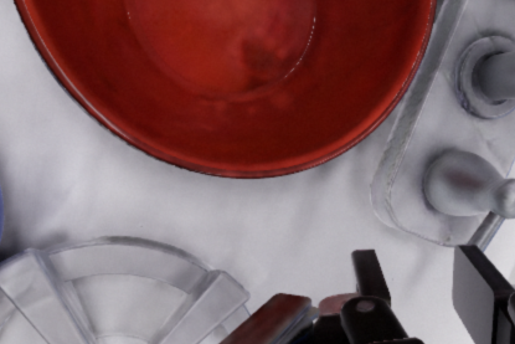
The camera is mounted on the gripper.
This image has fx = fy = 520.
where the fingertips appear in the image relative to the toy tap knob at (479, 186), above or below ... below
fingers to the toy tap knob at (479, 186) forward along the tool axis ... 4 centimetres
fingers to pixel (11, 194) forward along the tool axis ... 5 centimetres
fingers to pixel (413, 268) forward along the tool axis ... 9 centimetres
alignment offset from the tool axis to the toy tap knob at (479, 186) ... 3 centimetres to the right, 2 centimetres up
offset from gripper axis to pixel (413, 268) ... 2 centimetres to the right, 4 centimetres down
